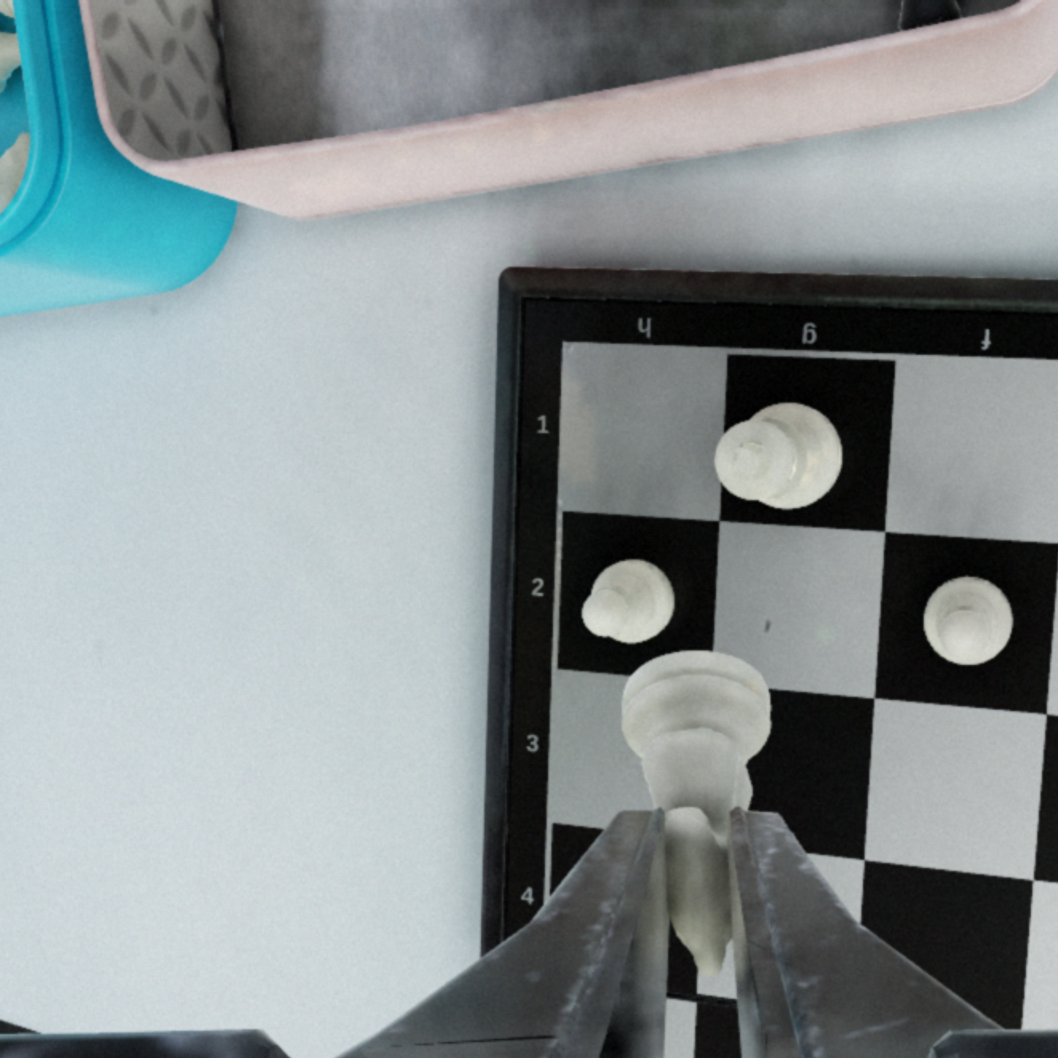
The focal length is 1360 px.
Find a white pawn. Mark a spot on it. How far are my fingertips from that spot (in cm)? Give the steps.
Where the fingertips would meet: pixel (695, 805), depth ≈ 14.1 cm
White pawn: pixel (975, 611), depth ≈ 23.6 cm
Ahead = object depth - fingertip depth = 23.6 - 14.1 = 9.5 cm
Right of the fingertips ≈ 4.8 cm
Down from the fingertips ≈ -1.8 cm
Distance = √(ahead² + right² + down²) = √(9.5² + 4.8² + (-1.8)²) = 10.8 cm
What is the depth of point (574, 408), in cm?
26.6
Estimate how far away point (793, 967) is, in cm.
9.4
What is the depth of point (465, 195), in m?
0.28
